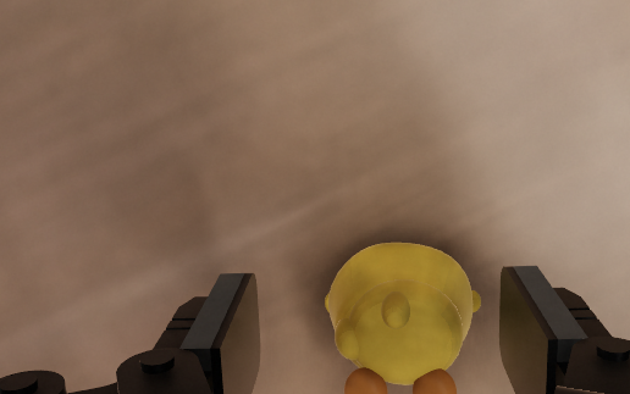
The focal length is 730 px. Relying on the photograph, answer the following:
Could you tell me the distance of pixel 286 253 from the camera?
183 millimetres

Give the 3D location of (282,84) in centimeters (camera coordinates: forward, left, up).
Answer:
(17.8, 0.8, 2.7)

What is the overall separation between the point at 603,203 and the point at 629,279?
2.0 centimetres

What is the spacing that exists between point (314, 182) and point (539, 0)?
70 mm

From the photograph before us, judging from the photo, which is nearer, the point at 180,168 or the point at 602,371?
the point at 602,371

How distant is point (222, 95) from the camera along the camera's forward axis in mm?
180

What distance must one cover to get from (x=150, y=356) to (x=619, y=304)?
0.392ft

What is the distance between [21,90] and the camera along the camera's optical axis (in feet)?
0.605

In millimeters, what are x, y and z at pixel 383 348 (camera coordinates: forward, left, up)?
(152, -14, -32)

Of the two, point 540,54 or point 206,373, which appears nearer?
point 206,373

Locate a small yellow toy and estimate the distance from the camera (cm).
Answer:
[383,328], 15.1 cm

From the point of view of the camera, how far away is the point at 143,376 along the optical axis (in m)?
0.109

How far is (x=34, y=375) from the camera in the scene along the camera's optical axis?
10.8 cm

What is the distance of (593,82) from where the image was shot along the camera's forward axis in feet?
0.562

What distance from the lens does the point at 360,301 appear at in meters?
0.157

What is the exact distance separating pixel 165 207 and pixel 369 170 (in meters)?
0.052

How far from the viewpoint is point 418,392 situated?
154 millimetres
